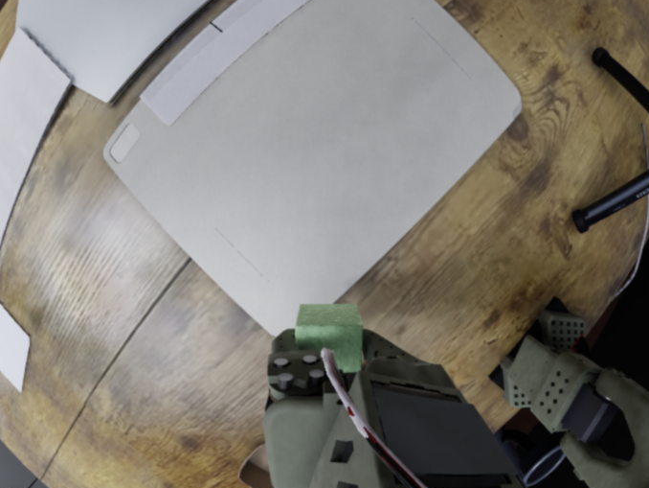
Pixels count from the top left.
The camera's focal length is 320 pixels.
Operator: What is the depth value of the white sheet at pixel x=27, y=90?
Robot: 193 millimetres.
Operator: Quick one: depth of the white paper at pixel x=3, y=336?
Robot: 241 millimetres.
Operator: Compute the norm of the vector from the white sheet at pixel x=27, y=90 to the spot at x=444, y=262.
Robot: 427 millimetres.
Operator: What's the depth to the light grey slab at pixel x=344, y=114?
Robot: 209 millimetres.
